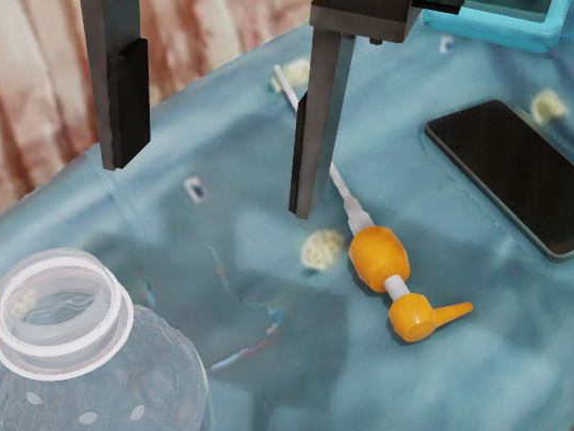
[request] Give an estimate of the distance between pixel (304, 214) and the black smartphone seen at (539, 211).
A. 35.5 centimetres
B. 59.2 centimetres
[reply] A
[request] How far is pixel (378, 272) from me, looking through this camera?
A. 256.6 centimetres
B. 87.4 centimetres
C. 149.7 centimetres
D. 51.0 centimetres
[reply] D
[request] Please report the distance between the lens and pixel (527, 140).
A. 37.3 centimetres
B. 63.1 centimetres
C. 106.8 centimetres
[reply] B
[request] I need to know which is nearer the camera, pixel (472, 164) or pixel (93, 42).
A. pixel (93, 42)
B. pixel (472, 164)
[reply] A
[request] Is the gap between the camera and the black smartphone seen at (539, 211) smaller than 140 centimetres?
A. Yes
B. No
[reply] A
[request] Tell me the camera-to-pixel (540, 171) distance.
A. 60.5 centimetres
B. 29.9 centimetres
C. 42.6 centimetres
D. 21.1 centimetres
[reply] A
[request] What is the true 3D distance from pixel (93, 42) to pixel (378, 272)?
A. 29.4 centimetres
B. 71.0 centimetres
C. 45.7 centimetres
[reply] A
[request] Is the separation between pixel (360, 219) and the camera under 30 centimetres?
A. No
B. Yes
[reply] A
